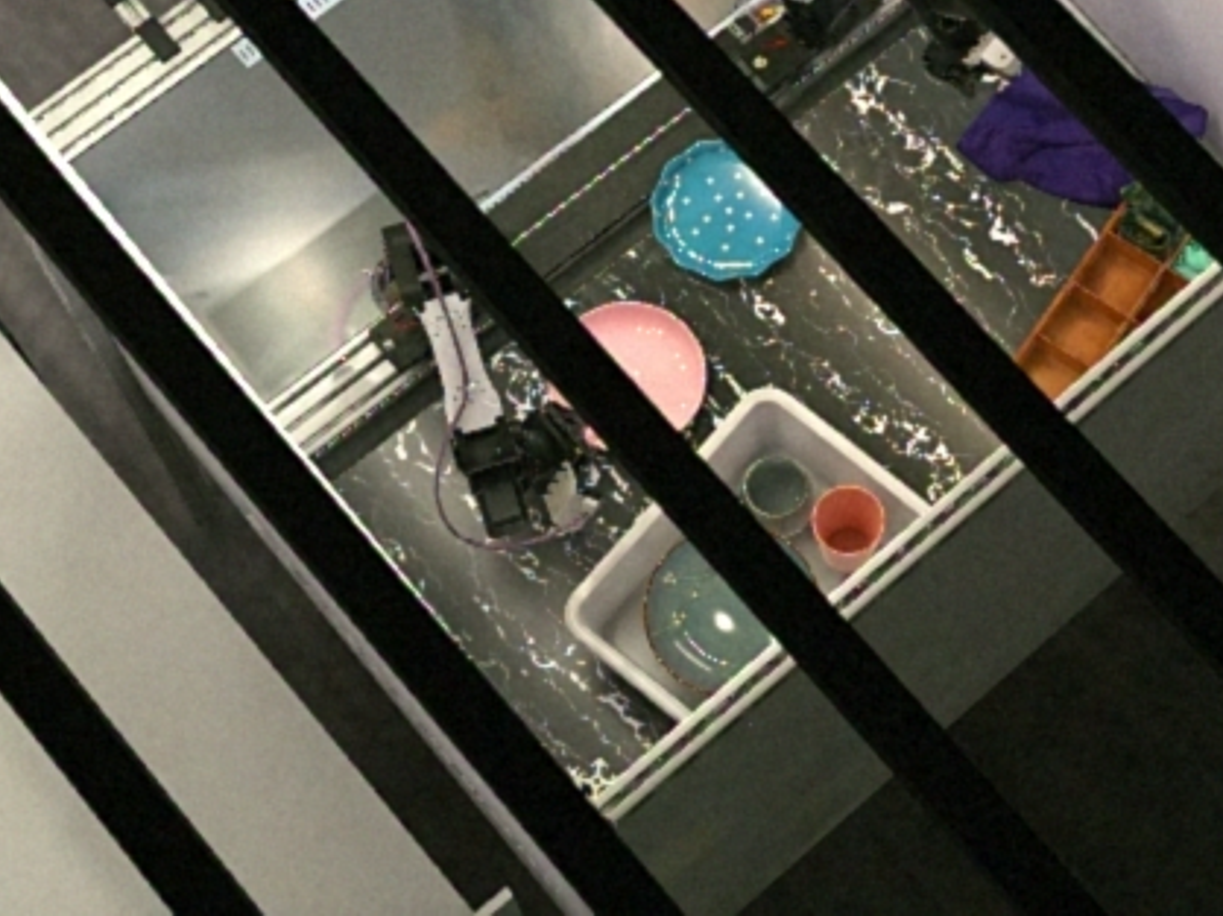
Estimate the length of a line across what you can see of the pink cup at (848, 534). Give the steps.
True size ≈ 11.1 cm
Edges: (848, 486), (848, 573)
Size in pixels = 573 − 486 = 87 px
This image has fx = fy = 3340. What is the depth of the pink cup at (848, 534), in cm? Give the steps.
Distance = focal length × true size / size in pixels = 3340 × 11.1 / 87 = 426.1 cm
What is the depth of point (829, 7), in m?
4.271
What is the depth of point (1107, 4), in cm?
440.0
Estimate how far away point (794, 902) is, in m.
4.752
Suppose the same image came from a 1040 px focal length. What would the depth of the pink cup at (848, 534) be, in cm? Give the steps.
Distance = focal length × true size / size in pixels = 1040 × 11.1 / 87 = 132.7 cm
